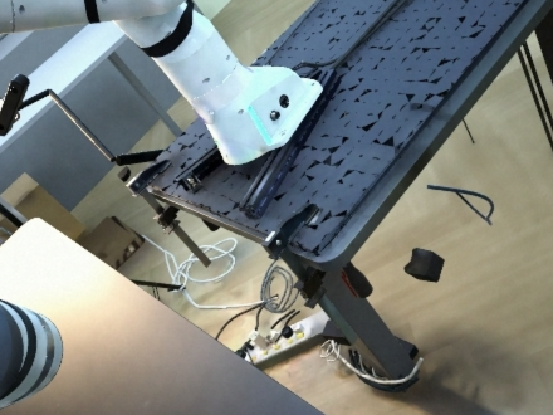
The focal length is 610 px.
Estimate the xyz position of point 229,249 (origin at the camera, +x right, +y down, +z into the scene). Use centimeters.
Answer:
(-17.8, 16.0, 233.2)

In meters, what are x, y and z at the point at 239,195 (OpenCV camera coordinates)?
(-0.064, -0.021, 1.070)

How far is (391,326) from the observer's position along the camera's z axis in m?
1.648

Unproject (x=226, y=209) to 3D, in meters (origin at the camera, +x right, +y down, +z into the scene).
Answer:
(-0.085, 0.003, 1.060)

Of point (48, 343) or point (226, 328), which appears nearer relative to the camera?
point (48, 343)

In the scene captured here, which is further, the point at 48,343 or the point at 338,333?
the point at 338,333

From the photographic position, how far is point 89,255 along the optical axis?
1232 millimetres

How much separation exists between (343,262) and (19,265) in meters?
0.853

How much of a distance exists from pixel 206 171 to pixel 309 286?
14.46 inches

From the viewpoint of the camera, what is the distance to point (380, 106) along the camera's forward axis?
3.364ft

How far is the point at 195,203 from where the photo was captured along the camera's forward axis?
114.1cm

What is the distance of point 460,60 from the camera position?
0.989 meters

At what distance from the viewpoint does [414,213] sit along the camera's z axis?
6.248 feet

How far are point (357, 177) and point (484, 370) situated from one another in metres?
0.746

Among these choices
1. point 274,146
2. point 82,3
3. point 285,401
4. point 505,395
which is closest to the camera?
point 285,401

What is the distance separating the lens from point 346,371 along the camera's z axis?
1.630 m

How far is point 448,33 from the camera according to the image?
1.074 m

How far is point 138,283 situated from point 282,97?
1217 mm

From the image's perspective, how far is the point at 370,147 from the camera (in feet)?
3.135

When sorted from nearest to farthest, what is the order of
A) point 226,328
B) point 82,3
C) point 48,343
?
point 48,343 → point 82,3 → point 226,328

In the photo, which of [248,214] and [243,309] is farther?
[243,309]

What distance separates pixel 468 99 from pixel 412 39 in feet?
0.831

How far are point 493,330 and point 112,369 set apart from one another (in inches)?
37.19
